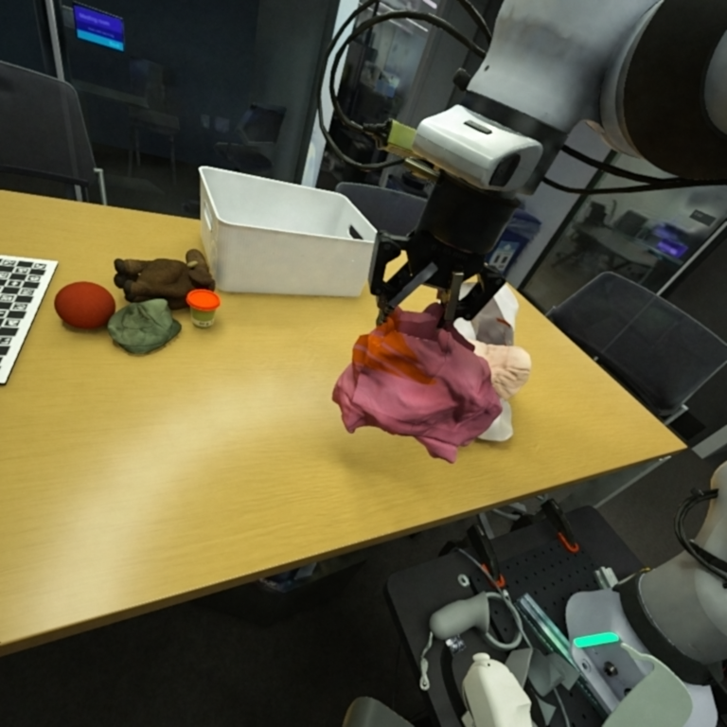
1. So how far away from us is the pink cloth located at 446,386 in this picture?
41.2 cm.
2. How far into the scene is the controller located at 479,610, counting from the camera?
56.6 cm.
3. For this image, determine the depth of the white box located at 308,246.
79.3 cm.
4. What distance separates the chair located at 678,367 from the camera?
118.9 cm.
5. I'm trying to figure out if the surface at 365,274 or the surface at 345,702 is closer to the camera. Which?
The surface at 365,274.
6. What's the distance from my viewpoint to the surface at 505,500?
62.6 cm.
7. Looking at this photo, what's the depth of the surface at 107,319?
60.0 cm.
8. farther from camera: the surface at 492,443 or the surface at 182,364?
The surface at 492,443.
